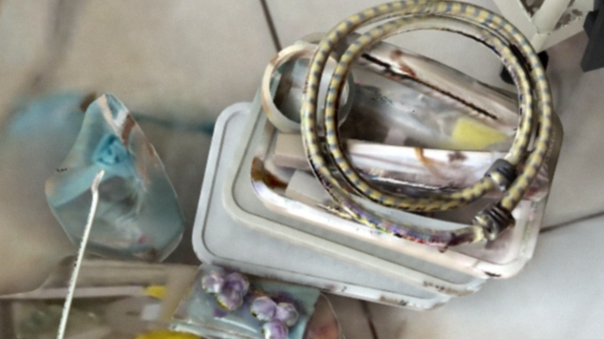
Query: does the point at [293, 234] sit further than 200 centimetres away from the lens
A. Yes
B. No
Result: B.
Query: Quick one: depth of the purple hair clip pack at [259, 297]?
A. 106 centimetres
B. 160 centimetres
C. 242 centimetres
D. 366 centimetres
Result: A.
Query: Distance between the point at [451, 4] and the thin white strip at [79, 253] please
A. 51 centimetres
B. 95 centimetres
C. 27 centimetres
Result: C.
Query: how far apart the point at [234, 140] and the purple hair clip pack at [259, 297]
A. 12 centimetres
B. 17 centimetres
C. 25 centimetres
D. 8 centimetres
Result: A.
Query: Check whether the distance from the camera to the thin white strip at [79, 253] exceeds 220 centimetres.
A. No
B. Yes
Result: A.
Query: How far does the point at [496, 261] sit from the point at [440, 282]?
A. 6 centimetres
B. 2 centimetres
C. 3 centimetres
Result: A.
